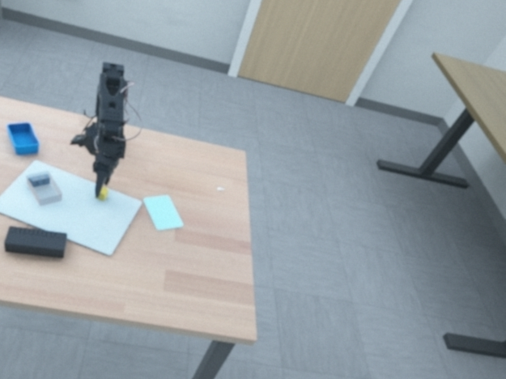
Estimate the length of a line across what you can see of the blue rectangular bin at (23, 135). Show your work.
Real span ≈ 6.8 cm
Edges: (11, 143), (34, 133)
Span in pixels = √((34 − 11)² + (143 − 133)²) = 25 px
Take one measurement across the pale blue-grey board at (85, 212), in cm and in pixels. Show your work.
Real span ≈ 29.4 cm
Edges: (12, 183), (126, 228)
Span in pixels = √((126 − 12)² + (228 − 183)²) = 123 px
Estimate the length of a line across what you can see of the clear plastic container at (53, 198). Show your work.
Real span ≈ 6.2 cm
Edges: (32, 194), (55, 181)
Span in pixels = √((55 − 32)² + (194 − 181)²) = 26 px
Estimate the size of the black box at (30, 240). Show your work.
Real span ≈ 12.4 cm
Edges: (4, 238), (66, 245)
Span in pixels = √((66 − 4)² + (245 − 238)²) = 62 px
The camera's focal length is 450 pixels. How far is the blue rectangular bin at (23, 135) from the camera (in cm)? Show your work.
Distance = focal length × real span / span in pixels = 450 × 6.8 / 25 = 122.4 cm
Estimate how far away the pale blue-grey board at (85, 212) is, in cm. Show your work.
Distance = focal length × real span / span in pixels = 450 × 29.4 / 123 = 107.6 cm
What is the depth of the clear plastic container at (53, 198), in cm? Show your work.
Distance = focal length × real span / span in pixels = 450 × 6.2 / 26 = 107.3 cm
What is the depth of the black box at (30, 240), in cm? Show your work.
Distance = focal length × real span / span in pixels = 450 × 12.4 / 62 = 90.0 cm
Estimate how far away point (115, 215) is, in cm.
108.6
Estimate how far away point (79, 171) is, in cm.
116.7
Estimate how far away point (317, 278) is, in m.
2.162
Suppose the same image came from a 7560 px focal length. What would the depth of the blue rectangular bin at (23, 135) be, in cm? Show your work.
Distance = focal length × real span / span in pixels = 7560 × 6.8 / 25 = 2056.3 cm
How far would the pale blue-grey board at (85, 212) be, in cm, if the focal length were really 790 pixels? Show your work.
Distance = focal length × real span / span in pixels = 790 × 29.4 / 123 = 188.8 cm
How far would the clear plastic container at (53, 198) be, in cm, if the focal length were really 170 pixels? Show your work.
Distance = focal length × real span / span in pixels = 170 × 6.2 / 26 = 40.5 cm
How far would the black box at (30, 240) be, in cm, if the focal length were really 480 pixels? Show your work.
Distance = focal length × real span / span in pixels = 480 × 12.4 / 62 = 96.0 cm
